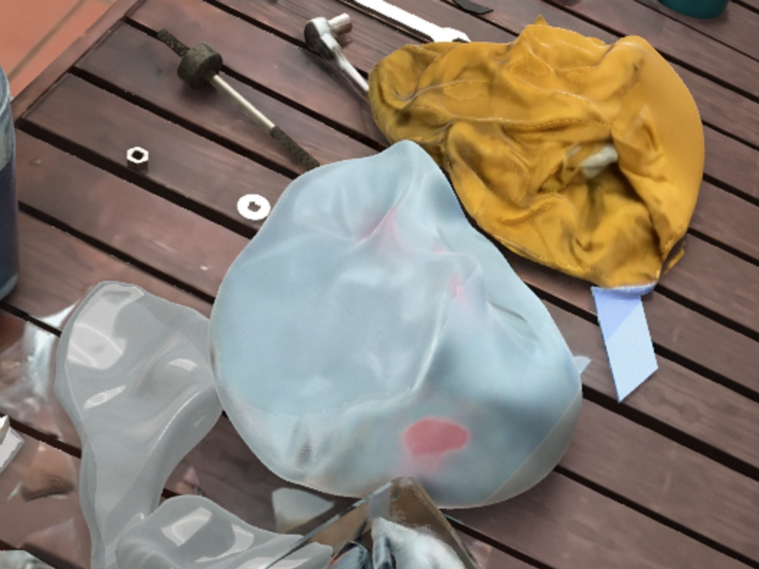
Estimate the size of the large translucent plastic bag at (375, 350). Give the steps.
Physical span ≈ 22.7 cm
Opposite edges: (270, 211), (493, 504)
Span in pixels = √((493 - 270)² + (504 - 211)²) = 368 px
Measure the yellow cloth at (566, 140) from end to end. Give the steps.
Physical span ≈ 29.6 cm
Opposite edges: (376, 63), (698, 194)
Span in pixels = √((698 - 376)² + (194 - 63)²) = 348 px
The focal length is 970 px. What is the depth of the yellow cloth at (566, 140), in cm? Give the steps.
Distance = focal length × physical span / span in pixels = 970 × 29.6 / 348 = 82.5 cm
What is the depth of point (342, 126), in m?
0.822
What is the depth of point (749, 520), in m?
0.708
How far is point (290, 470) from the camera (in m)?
0.547
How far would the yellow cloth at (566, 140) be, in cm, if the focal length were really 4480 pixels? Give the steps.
Distance = focal length × physical span / span in pixels = 4480 × 29.6 / 348 = 381.1 cm
